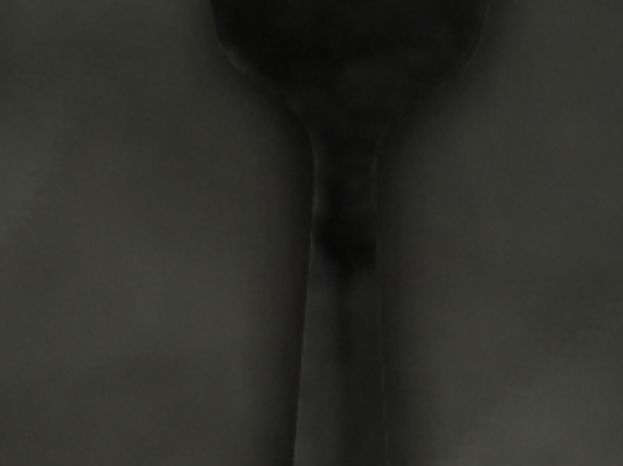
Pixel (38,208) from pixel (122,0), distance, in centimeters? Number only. 2.7
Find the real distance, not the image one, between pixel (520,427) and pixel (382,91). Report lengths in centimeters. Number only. 5.4
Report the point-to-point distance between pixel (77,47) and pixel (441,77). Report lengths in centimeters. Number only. 3.8
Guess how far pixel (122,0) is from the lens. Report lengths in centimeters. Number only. 13.6
